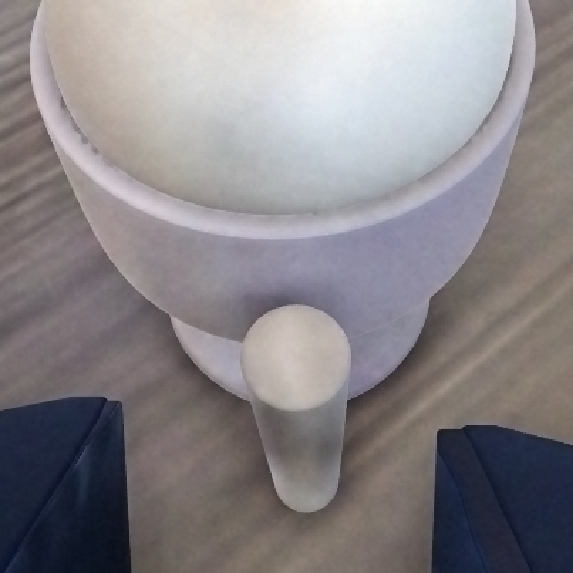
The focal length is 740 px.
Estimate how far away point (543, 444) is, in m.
0.063
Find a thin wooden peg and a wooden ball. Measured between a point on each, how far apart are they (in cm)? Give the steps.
Thin wooden peg: pixel (303, 467), depth ≈ 7.4 cm
Wooden ball: pixel (295, 29), depth ≈ 4.8 cm
Offset across the image ≈ 3.8 cm
Depth offset = 7.4 - 4.8 = 2.6 cm
Total distance = √(offset across the image² + depth offset²) = √(3.8² + 2.6²) = 4.6 cm
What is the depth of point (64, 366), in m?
0.111
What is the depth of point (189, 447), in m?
0.105
